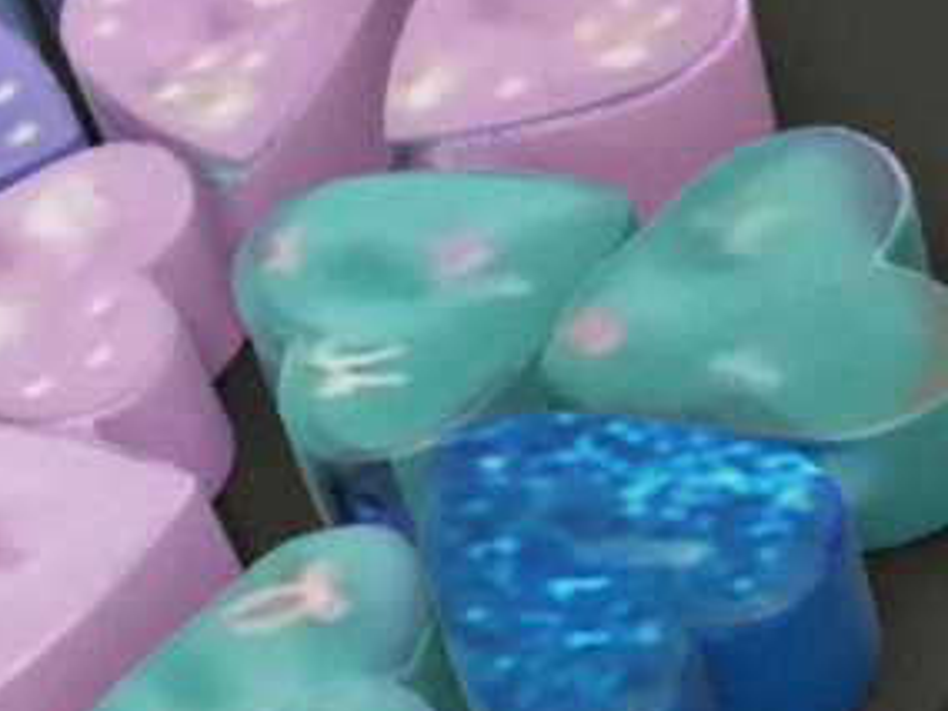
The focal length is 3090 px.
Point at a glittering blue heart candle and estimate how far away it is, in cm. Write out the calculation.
Position in the image: (709, 579)
Opposite edges: (457, 673), (864, 562)
Apparent span = sqrt((864 - 457)^2 + (673 - 562)^2) = 422 px
Physical span ≈ 3.9 cm
Distance from the camera = focal length * physical span / apparent span = 3090 * 3.9 / 422 = 28.6 cm
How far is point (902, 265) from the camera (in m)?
0.306
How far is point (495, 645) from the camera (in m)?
0.287
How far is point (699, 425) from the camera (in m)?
0.298
